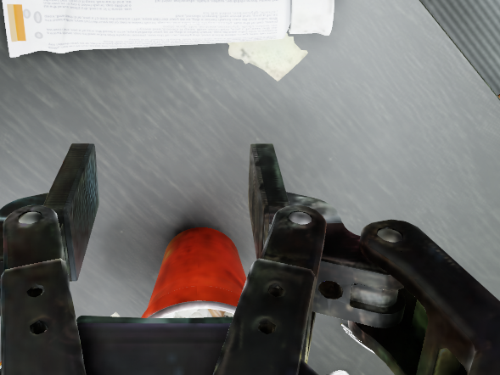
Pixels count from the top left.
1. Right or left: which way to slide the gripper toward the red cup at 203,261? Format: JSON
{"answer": "right"}
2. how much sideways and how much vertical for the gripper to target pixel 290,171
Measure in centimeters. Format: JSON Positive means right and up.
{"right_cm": 6.6, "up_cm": -8.5}
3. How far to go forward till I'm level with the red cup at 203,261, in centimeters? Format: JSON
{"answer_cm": 9.6}
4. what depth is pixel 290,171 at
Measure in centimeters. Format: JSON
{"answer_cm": 34.2}
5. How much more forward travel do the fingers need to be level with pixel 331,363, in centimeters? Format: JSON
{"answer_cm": 13.5}
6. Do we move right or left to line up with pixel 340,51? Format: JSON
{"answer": "right"}
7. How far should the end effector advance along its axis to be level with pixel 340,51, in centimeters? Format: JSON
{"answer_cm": 15.4}
